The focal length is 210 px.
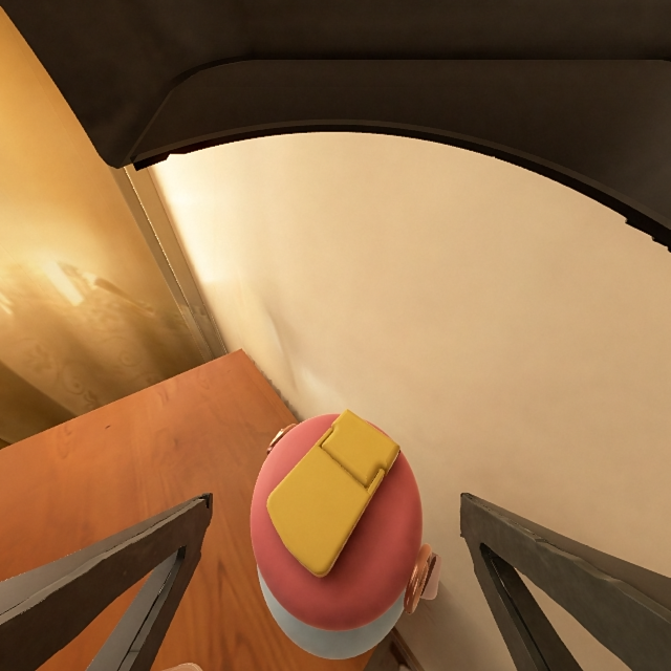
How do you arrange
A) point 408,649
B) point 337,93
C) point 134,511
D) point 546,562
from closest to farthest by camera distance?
1. point 337,93
2. point 546,562
3. point 134,511
4. point 408,649

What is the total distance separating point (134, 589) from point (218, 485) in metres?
0.10

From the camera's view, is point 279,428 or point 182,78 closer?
point 182,78

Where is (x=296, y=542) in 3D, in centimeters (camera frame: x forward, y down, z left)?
(6.4, 6.3, 1.2)

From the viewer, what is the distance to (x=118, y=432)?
347 mm

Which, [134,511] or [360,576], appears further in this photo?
[134,511]

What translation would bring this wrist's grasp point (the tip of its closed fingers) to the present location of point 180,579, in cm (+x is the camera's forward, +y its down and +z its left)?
(-1.5, 0.8, 4.5)

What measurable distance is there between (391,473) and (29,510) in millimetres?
477

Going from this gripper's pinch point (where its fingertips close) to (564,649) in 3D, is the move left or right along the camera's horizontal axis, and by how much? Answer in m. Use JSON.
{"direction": "right", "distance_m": 0.054}

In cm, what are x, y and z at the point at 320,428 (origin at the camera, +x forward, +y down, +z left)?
(10.1, 4.5, 0.7)

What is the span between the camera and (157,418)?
1.203 ft

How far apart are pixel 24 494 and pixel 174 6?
53.6 centimetres

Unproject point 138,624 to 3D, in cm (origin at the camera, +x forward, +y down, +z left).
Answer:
(5.2, 7.2, 4.9)

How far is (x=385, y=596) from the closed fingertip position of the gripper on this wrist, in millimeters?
25

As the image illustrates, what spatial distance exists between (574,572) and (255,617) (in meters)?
0.30

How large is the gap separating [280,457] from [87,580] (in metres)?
0.06

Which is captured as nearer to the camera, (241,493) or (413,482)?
(413,482)

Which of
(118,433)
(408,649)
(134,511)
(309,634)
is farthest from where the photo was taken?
(408,649)

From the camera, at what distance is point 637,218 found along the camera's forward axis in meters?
0.01

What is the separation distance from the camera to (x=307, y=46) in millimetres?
16

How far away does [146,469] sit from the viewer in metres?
0.30

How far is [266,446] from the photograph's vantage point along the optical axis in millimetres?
329

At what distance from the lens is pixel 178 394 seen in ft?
1.34

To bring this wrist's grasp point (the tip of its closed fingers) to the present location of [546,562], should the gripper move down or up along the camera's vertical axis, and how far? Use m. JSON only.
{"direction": "up", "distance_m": 0.016}

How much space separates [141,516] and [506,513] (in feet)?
1.29

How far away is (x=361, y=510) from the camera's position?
0.07m

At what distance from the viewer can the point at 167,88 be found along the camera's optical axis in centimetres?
1.4
